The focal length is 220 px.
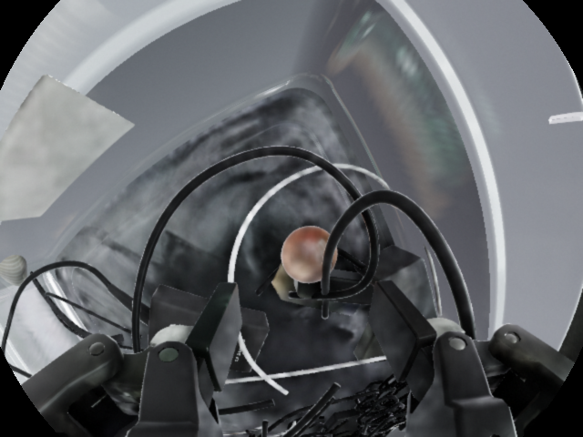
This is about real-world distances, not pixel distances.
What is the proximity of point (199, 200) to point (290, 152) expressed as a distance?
7.8cm

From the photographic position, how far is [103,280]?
11.3 cm

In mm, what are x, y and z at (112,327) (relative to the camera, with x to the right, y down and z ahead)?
(-176, 107, 146)

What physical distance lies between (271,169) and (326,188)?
42 millimetres

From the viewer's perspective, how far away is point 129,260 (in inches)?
5.64

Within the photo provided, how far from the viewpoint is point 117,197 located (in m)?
0.138

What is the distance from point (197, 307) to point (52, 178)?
0.396 feet

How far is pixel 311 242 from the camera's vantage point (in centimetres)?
11.5

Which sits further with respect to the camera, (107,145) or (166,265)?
(166,265)

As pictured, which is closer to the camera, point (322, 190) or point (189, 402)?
point (189, 402)

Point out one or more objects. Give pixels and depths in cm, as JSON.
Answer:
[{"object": "black cables", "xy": [392, 259], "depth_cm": 14.3}, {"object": "ball", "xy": [296, 256], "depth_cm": 11.4}]

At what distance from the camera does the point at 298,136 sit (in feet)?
0.489

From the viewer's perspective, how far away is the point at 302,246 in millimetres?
114

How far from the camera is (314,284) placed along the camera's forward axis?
139 mm

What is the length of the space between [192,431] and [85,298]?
0.229 m

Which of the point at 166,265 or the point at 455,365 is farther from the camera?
the point at 166,265

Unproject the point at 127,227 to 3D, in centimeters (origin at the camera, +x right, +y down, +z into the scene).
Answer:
(-13.0, 0.7, 14.0)

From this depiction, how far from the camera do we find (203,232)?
5.87 inches
